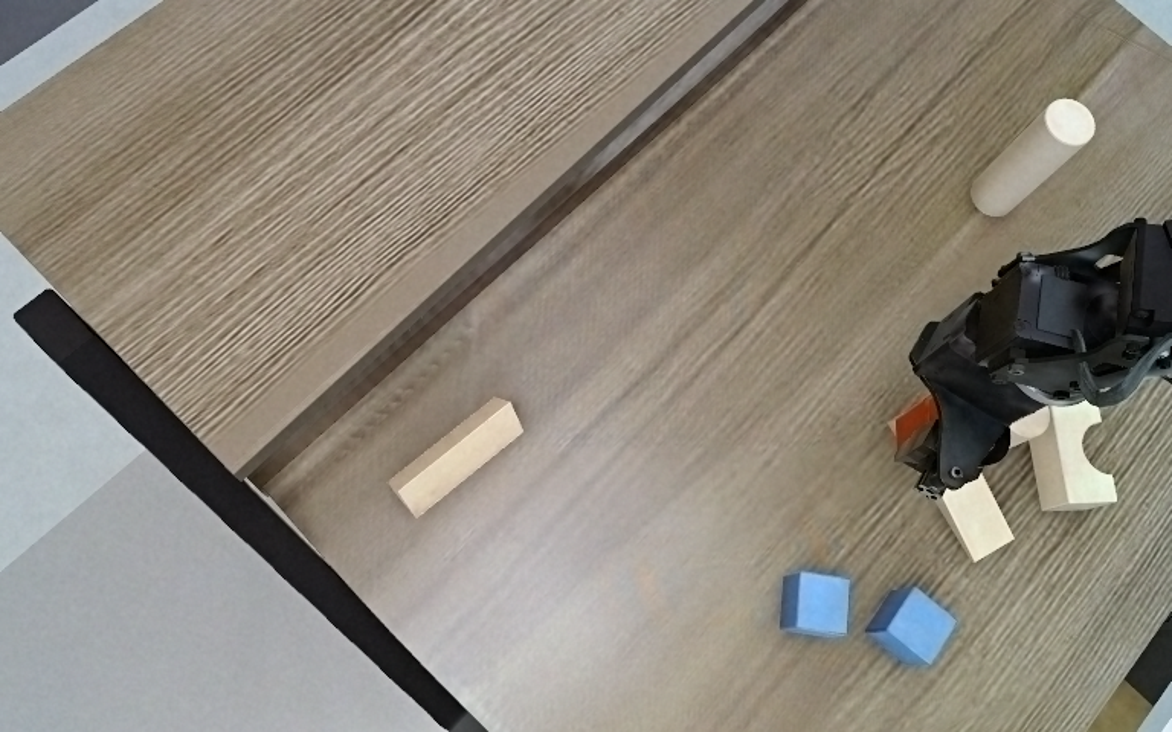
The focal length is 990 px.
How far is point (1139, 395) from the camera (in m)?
0.60
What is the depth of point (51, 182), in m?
0.42
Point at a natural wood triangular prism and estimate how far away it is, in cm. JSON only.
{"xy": [418, 485], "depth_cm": 51.4}
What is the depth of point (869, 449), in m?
0.57
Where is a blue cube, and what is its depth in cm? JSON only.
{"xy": [814, 613], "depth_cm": 50.8}
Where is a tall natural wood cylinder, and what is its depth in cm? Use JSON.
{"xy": [1058, 127], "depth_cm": 54.1}
